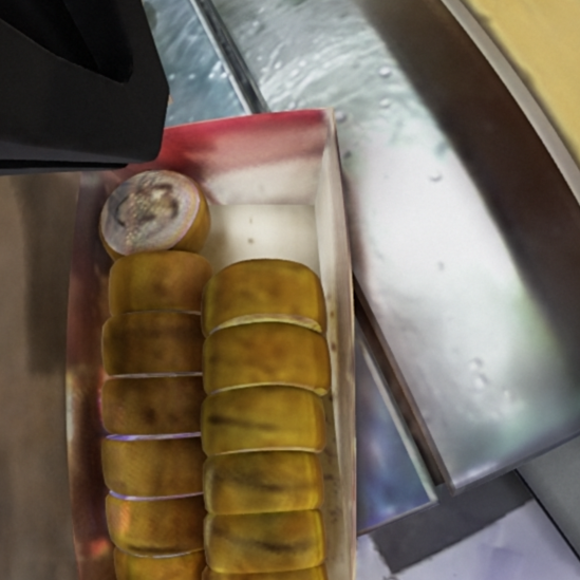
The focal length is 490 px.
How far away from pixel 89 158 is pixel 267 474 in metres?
0.12

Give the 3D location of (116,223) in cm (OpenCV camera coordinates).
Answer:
(-6.8, -2.7, 18.6)

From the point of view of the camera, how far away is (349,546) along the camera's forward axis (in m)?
0.17

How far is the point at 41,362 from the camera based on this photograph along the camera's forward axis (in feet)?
0.52

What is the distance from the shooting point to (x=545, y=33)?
0.09 metres

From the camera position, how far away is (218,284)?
0.16 metres

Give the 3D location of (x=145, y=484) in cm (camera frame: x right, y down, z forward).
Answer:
(-5.1, 6.5, 15.5)

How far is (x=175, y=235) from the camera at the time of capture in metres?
0.18

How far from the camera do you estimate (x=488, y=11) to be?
0.10m

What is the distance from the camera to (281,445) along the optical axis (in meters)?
0.15

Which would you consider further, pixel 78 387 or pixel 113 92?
pixel 78 387

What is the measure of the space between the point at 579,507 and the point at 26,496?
80.1 centimetres

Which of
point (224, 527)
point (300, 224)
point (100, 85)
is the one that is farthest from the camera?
point (300, 224)

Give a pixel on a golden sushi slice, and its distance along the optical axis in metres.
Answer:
(250, 474), 0.148 metres

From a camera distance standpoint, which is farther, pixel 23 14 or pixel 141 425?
pixel 141 425

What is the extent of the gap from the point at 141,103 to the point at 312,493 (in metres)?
0.13

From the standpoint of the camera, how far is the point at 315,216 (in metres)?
0.20

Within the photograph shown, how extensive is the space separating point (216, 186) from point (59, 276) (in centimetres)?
7.5
